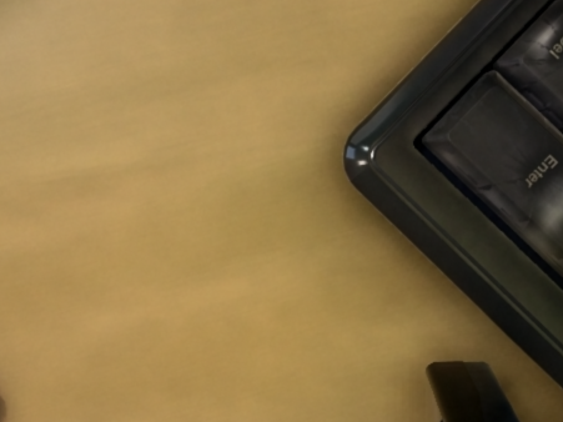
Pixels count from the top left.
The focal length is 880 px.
The z-distance from the camera to point <491, 74> is 15.8 cm.
The camera is separated from point <55, 295> by 17.4 cm.
The distance from the camera to point <107, 207> is 17.4 cm.
Point <1, 314> and point <491, 74> sit about 10.4 cm from each other.
